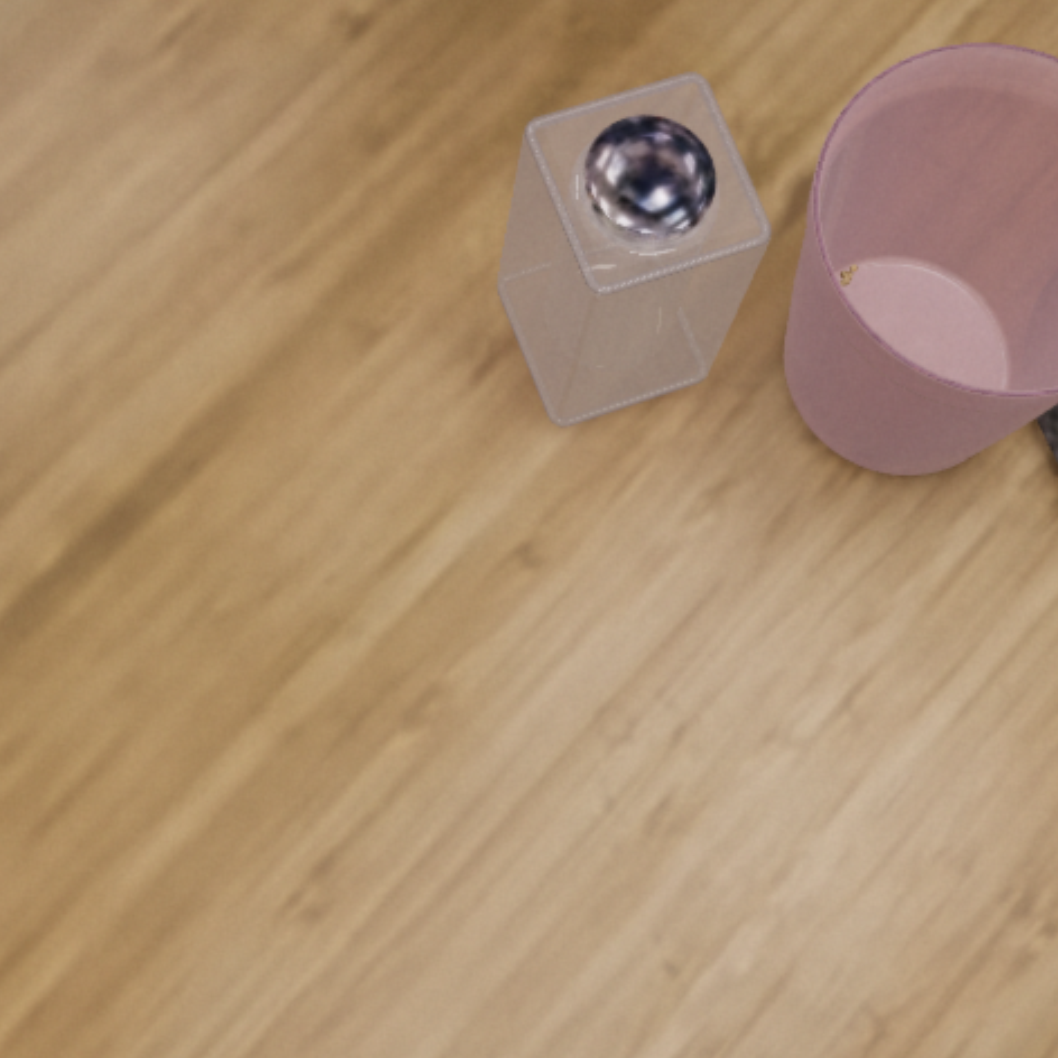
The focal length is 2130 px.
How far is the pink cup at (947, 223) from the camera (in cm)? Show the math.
Actual size ≈ 7.5 cm
Edges: (865, 84), (1054, 405)
Apparent size = √((1054 − 865)² + (405 − 84)²) = 373 px
Distance = focal length × actual size / apparent size = 2130 × 7.5 / 373 = 42.8 cm
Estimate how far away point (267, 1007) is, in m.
0.441
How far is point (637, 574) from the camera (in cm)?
47.5
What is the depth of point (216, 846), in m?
0.447
